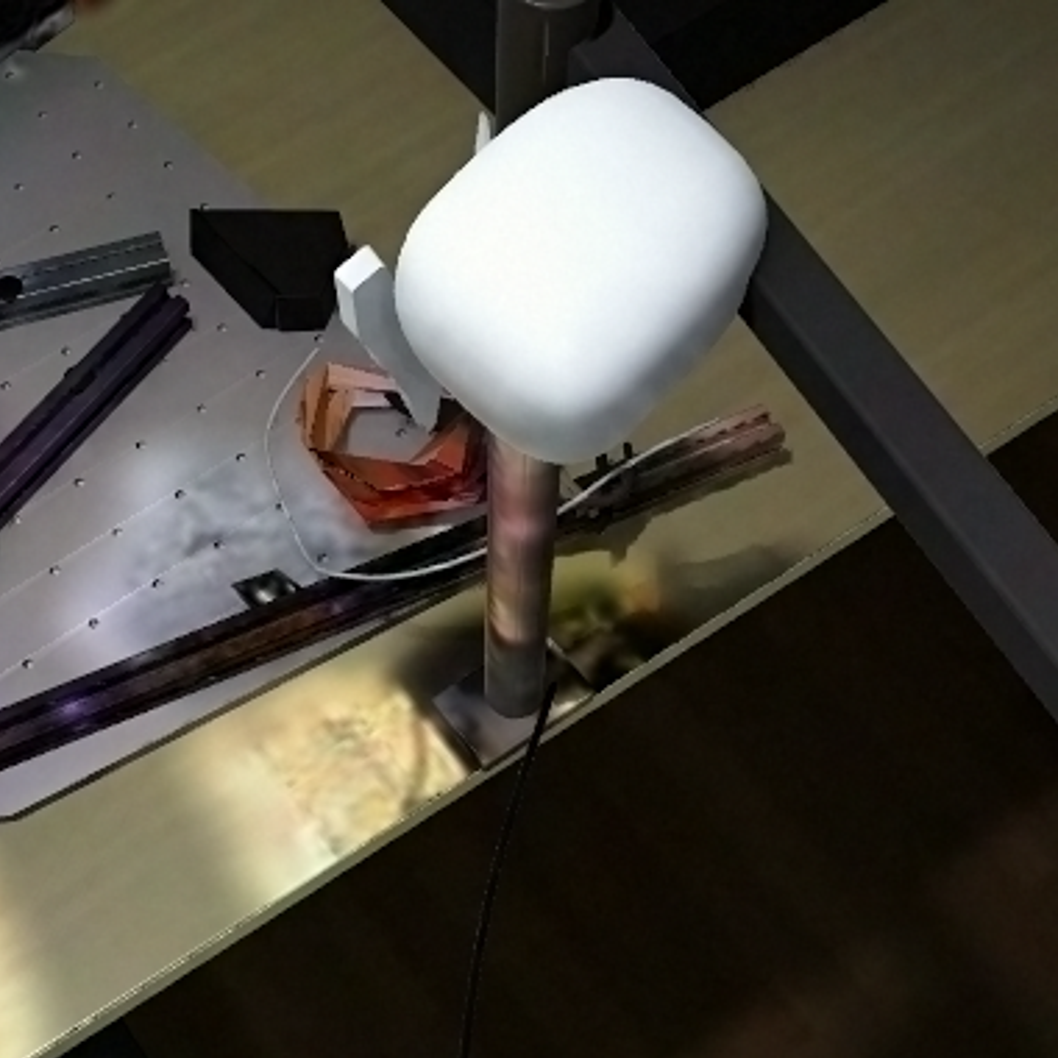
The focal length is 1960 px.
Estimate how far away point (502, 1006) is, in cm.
182.2
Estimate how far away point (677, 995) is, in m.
1.82
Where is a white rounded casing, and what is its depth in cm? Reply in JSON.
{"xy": [627, 199], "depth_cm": 51.9}
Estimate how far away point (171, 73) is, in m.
1.23
